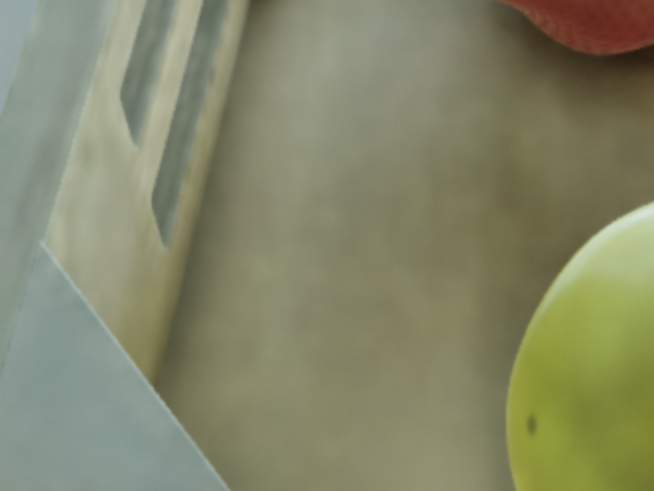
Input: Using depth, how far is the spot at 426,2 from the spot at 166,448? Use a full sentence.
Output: The 3D distance between the spot at 426,2 and the spot at 166,448 comes to 112 mm.
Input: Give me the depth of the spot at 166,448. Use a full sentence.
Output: In camera coordinates, the spot at 166,448 has a depth of 184 mm.
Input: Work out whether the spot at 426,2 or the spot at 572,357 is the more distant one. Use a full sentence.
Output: Of the spot at 426,2 and the spot at 572,357, the camera is farther from the spot at 426,2.
